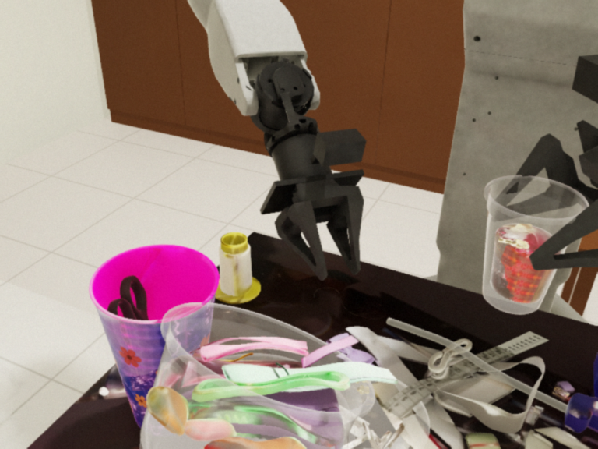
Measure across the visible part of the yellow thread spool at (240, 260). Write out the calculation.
Actual span ≈ 8.0 cm
Edge pixels: (237, 303), (242, 233)
Apparent span = √((242 - 237)² + (303 - 233)²) = 70 px
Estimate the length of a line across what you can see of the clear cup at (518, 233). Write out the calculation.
Actual span ≈ 11.0 cm
Edge pixels: (486, 300), (545, 178)
Apparent span = √((545 - 486)² + (300 - 178)²) = 136 px
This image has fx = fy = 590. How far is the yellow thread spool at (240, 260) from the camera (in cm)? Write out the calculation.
Depth = focal length × actual span / apparent span = 590 × 8.0 / 70 = 67.4 cm
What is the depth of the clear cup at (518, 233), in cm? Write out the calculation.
Depth = focal length × actual span / apparent span = 590 × 11.0 / 136 = 47.7 cm
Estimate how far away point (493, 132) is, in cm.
74.3
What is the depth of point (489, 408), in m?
0.51
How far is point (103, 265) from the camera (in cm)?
46.4
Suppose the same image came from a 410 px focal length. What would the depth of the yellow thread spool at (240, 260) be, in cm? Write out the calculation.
Depth = focal length × actual span / apparent span = 410 × 8.0 / 70 = 46.9 cm
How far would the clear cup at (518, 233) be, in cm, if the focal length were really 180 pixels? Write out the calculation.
Depth = focal length × actual span / apparent span = 180 × 11.0 / 136 = 14.6 cm
